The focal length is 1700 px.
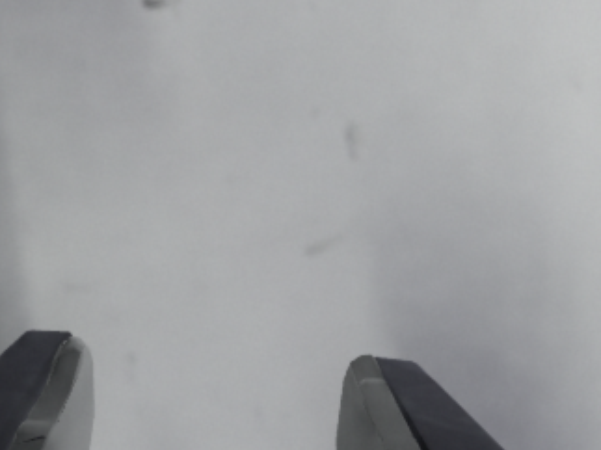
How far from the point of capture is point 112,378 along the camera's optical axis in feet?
0.763

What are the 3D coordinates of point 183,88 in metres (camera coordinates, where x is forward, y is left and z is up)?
(0.223, 0.015, 0.018)

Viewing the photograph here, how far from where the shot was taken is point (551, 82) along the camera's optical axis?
21.9 centimetres

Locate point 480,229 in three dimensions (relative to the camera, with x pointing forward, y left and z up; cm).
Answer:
(22.4, -2.3, -0.1)

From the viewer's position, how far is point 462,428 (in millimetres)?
125

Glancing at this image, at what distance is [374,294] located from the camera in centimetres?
22.7

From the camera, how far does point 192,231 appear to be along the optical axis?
227 millimetres

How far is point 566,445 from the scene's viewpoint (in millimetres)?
230

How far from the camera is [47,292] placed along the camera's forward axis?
0.230 m

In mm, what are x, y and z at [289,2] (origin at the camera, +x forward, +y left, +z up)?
(219, 1, 29)

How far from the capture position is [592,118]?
0.220 meters

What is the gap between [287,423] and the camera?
23.2cm
